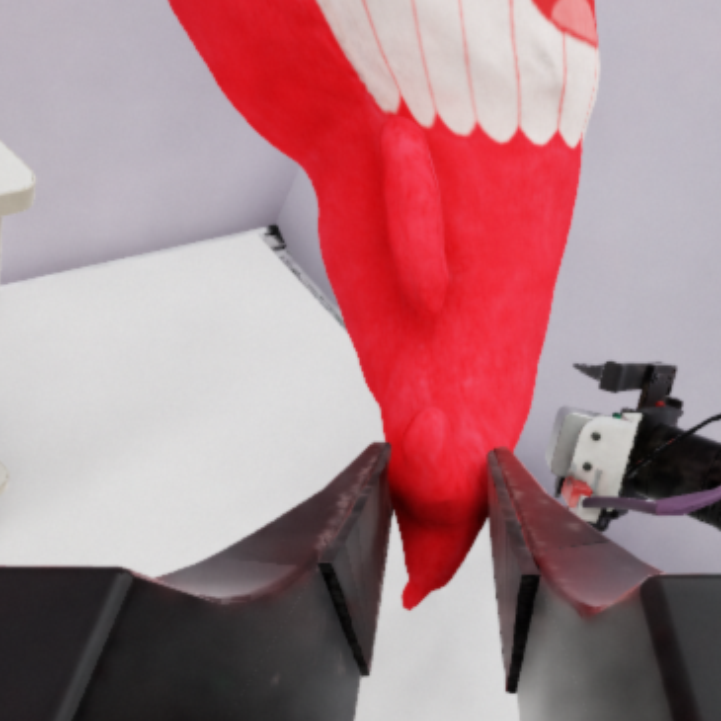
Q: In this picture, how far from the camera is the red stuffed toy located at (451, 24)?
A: In this image, the depth of the red stuffed toy located at (451, 24) is roughly 4.8 in.
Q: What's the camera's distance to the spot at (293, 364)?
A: From where the picture was taken, the spot at (293, 364) is about 30.3 in away.
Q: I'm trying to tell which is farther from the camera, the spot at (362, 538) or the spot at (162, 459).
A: Seen from the camera, of the spot at (362, 538) and the spot at (162, 459) the further one is the spot at (162, 459).
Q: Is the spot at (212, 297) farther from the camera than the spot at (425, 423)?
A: Yep.
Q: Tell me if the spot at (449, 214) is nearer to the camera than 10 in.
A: Yep.
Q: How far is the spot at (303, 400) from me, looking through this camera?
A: The distance from the camera to the spot at (303, 400) is 29.1 in.
